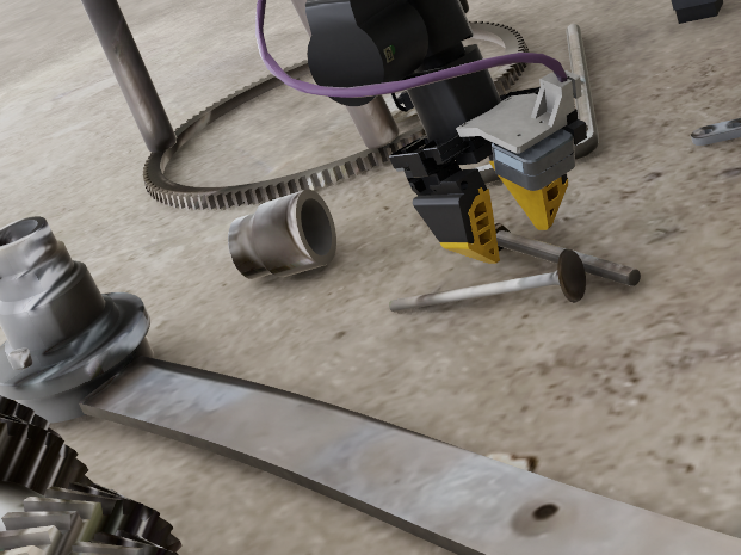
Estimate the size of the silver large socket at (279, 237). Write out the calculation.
Real span ≈ 8.8 cm
Endpoints: (230, 253), (333, 221)
Apparent span = √((333 − 230)² + (253 − 221)²) = 108 px
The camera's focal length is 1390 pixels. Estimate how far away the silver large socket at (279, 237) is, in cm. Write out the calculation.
Distance from the camera = focal length × real span / apparent span = 1390 × 8.8 / 108 = 113.3 cm
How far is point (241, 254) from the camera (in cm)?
109.9
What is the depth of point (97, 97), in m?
1.899
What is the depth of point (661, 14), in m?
1.394
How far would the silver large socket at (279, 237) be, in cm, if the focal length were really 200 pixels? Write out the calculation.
Distance from the camera = focal length × real span / apparent span = 200 × 8.8 / 108 = 16.3 cm
